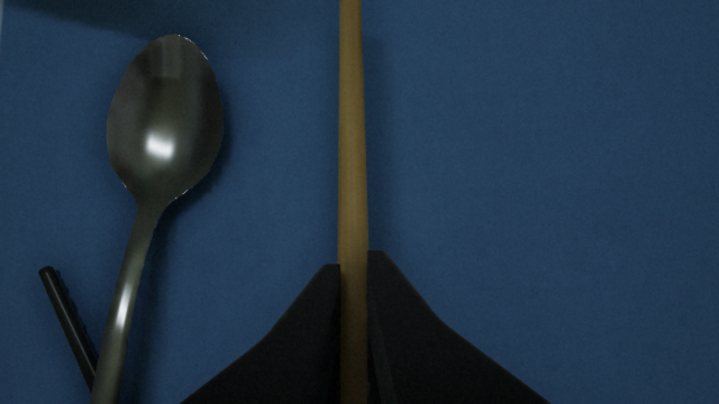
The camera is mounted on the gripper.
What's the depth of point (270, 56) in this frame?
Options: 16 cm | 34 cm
16 cm
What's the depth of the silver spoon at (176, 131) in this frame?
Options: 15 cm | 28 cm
15 cm
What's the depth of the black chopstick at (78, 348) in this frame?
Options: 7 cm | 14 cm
14 cm
